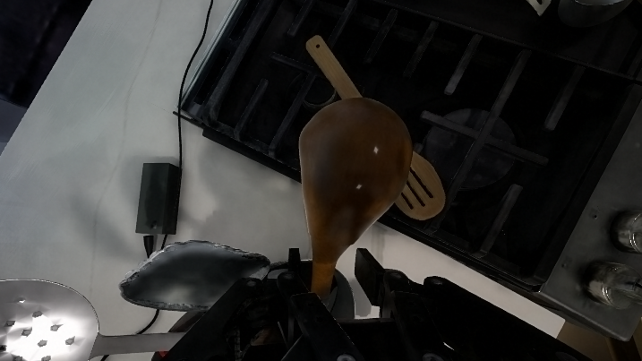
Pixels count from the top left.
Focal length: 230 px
* **the range knob at (619, 289) in-plane fingertip correction (cm):** 33.2 right, 6.9 down
* **side offset from the gripper to the slotted wooden turner at (419, 162) (cm):** 14.0 right
* **hand move to the point at (577, 303) (cm):** 32.0 right, 10.0 down, 7.0 forward
* **the slotted wooden turner at (419, 162) above/below tool axis (wrist cam) (cm):** 6.3 up
* **the point at (620, 248) vs the black stovetop grate at (563, 225) closer to fingers:** black stovetop grate at (563, 225)
* **the range knob at (619, 289) depth along approach from the gripper tips (cm):** 5.0
* **wrist frame vert delta from the gripper axis to the point at (321, 57) (cm):** 20.4 up
* **gripper advance to level with the slotted wooden turner at (419, 162) (cm):** 13.6
